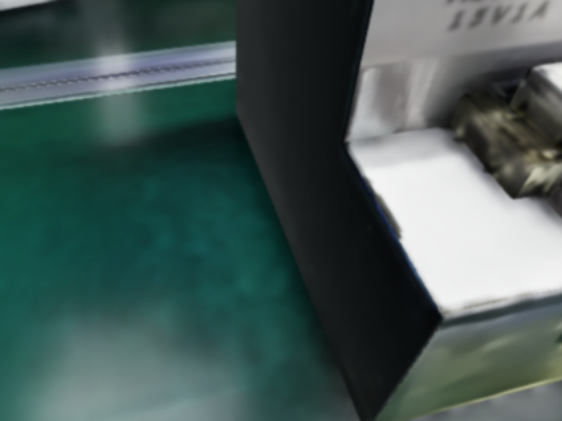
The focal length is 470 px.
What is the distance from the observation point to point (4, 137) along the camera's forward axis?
255 mm

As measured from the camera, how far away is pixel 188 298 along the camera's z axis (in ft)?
0.649

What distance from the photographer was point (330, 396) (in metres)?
0.177

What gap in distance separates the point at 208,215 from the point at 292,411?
0.319 ft

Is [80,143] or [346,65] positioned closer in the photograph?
[346,65]

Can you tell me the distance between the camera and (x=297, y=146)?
17.9cm

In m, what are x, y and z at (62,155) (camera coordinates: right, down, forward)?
(-0.122, -0.031, 0.248)

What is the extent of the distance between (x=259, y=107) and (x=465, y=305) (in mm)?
143

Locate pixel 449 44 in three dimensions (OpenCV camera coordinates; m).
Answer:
(0.044, -0.044, 0.126)

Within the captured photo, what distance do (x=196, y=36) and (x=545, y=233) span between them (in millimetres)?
296

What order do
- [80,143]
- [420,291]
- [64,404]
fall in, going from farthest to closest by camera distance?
[80,143] > [64,404] > [420,291]

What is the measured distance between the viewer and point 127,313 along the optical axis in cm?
19.1

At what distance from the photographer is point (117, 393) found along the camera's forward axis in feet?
0.556

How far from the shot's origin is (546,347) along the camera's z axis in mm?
148

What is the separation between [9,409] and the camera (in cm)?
16.2

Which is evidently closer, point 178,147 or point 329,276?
point 329,276

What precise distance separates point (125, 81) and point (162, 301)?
17.0 cm

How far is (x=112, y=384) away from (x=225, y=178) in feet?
0.380

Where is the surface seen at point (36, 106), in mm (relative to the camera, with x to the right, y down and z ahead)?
(-153, -65, 275)

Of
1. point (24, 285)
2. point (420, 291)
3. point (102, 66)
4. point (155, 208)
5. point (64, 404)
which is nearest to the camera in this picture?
point (420, 291)

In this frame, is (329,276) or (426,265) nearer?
(426,265)

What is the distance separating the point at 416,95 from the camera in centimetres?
13.6

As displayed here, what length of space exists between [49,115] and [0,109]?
0.033 m
